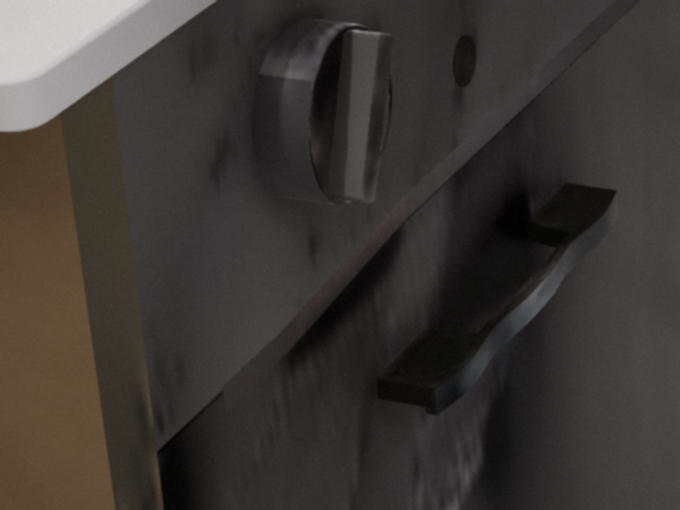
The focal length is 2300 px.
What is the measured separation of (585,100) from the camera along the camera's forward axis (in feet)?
2.337

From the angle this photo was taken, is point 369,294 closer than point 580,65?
Yes

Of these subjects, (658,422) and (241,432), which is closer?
(241,432)

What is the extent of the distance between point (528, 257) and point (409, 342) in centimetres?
7.7

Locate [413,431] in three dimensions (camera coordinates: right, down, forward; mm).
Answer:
(20, 49, 638)

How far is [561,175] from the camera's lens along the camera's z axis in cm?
70.4

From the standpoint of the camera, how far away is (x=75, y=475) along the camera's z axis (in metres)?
0.509

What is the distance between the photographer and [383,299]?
60.9 cm

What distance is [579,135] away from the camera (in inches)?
28.02

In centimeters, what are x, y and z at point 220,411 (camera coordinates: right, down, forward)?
(-2.8, 3.7, 54.3)

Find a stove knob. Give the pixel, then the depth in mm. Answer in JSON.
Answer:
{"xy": [318, 140], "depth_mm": 538}

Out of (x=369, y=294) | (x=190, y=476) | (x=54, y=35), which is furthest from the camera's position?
(x=369, y=294)

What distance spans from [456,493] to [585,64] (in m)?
0.140

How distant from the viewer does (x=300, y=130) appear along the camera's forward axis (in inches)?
20.86

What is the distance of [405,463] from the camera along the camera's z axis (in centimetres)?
63.6

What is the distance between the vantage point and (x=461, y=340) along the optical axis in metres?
0.626

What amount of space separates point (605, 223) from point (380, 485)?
0.387 feet

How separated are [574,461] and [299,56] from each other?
256 millimetres
